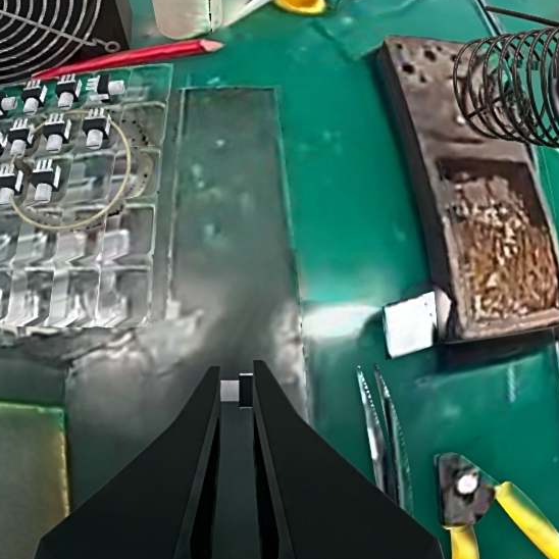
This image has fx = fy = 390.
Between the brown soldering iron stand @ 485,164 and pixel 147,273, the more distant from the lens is the brown soldering iron stand @ 485,164.
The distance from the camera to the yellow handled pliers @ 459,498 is 124 millimeters.
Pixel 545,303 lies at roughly 146 millimeters from the camera.
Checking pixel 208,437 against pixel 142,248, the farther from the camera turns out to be pixel 142,248.
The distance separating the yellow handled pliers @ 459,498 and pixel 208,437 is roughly 108 millimeters.
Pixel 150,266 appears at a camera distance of 134 millimeters.
